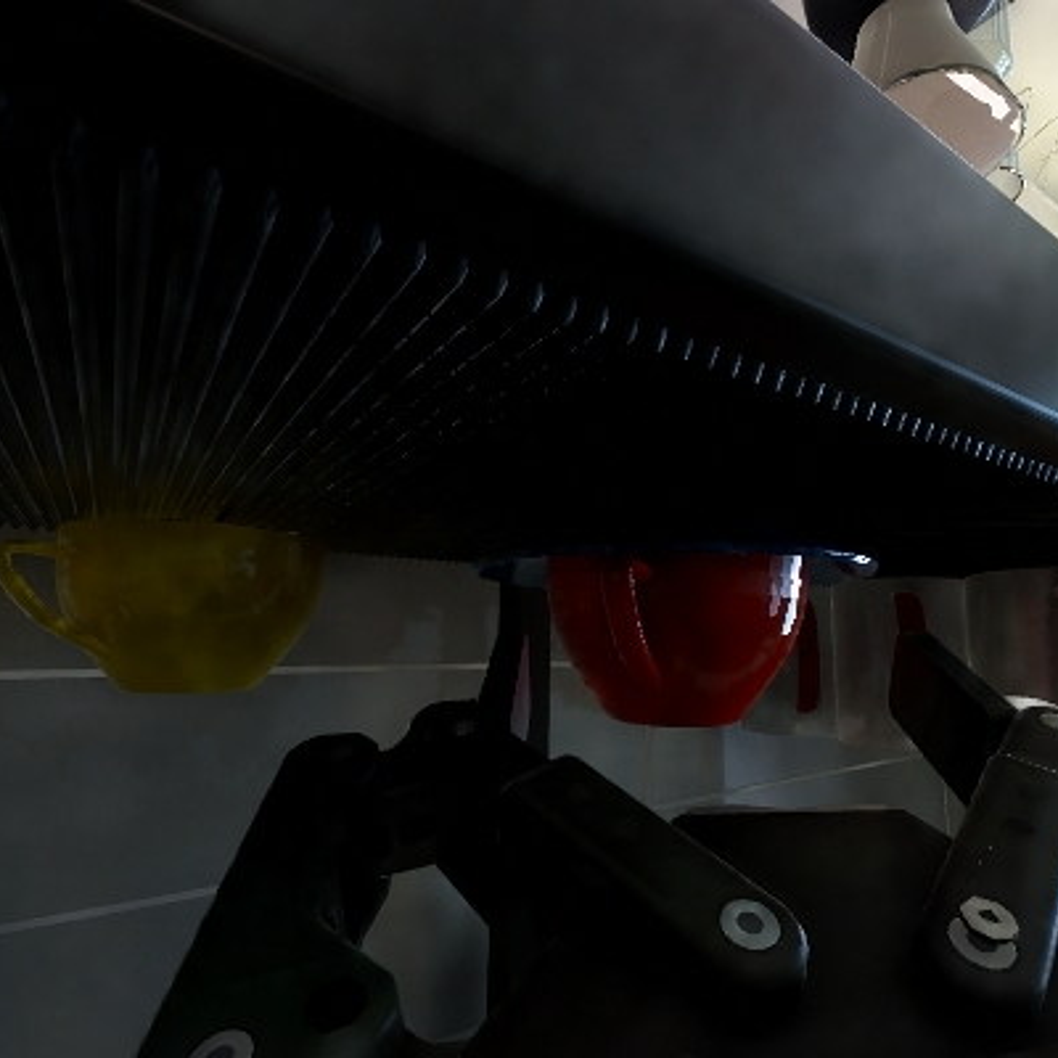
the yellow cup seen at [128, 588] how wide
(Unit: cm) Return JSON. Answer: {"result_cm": 6}
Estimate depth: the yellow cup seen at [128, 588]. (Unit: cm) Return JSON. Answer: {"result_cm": 23}
